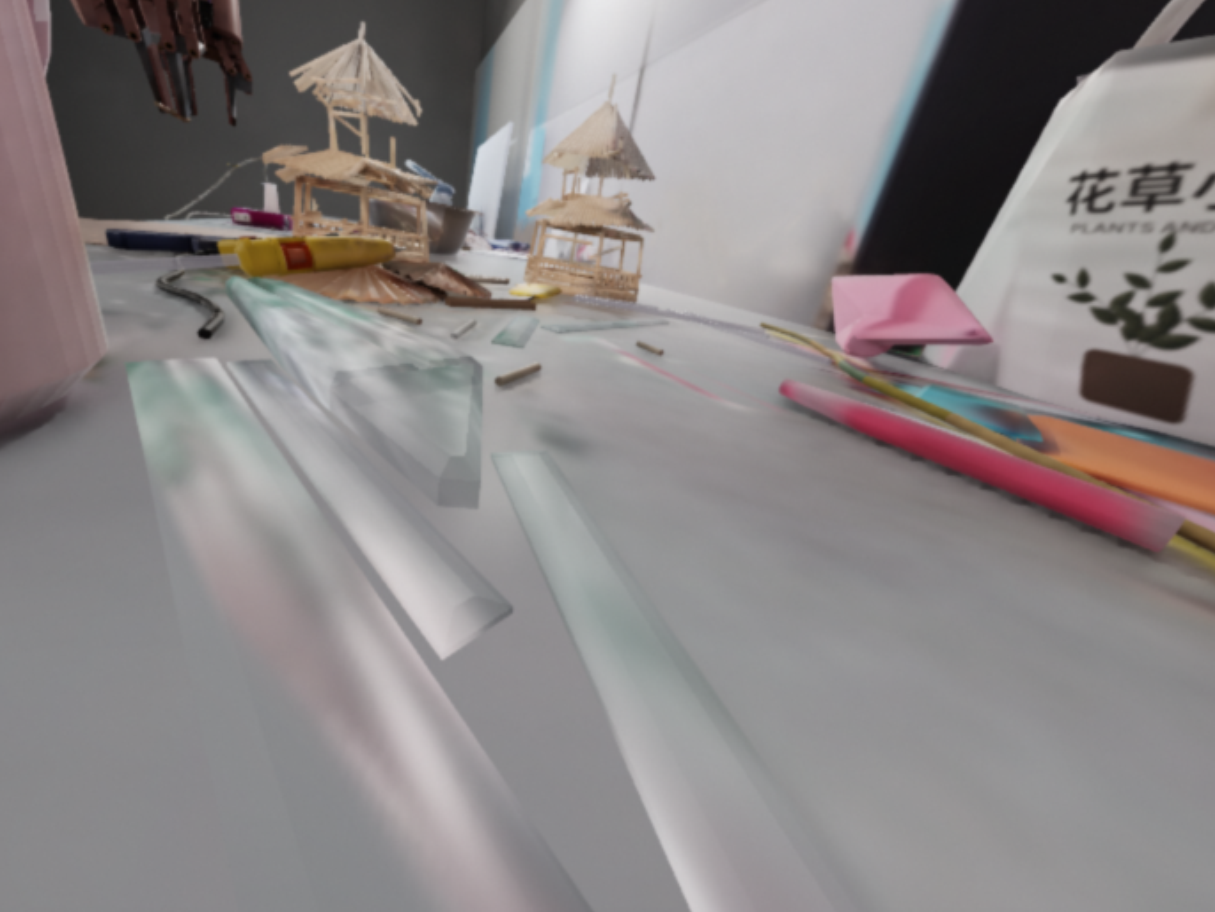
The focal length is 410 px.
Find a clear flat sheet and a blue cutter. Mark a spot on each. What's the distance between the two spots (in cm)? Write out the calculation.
Clear flat sheet: pixel (392, 407), depth ≈ 11.8 cm
Blue cutter: pixel (128, 236), depth ≈ 34.7 cm
Difference across the image ≈ 35.1 cm
Depth difference = 34.7 − 11.8 = 22.9 cm
Straight-line distance = √(difference across the image² + depth difference²) = √(35.1² + 22.9²) = 41.9 cm
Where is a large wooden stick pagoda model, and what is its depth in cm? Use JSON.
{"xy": [371, 89], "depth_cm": 63.0}
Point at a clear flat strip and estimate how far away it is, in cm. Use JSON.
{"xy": [275, 586], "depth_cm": 6.8}
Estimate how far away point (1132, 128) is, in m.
0.334
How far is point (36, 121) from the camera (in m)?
0.097
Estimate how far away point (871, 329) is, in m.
0.389
